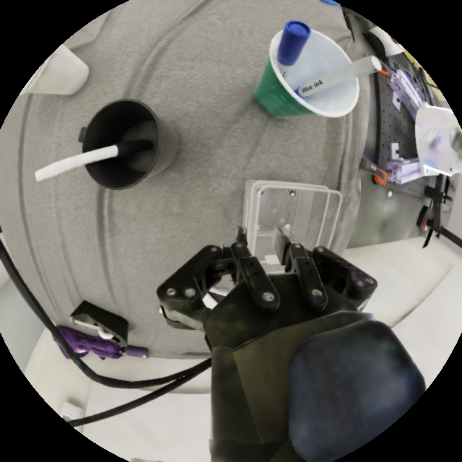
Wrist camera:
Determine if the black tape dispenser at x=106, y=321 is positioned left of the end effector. yes
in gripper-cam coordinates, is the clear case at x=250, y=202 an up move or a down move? up
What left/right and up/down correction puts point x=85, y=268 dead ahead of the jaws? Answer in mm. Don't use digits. three hundred thirty-one millimetres to the left; one hundred seven millimetres down
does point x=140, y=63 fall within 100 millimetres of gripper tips no
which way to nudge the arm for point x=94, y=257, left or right left
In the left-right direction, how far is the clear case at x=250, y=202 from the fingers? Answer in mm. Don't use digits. seven millimetres to the left
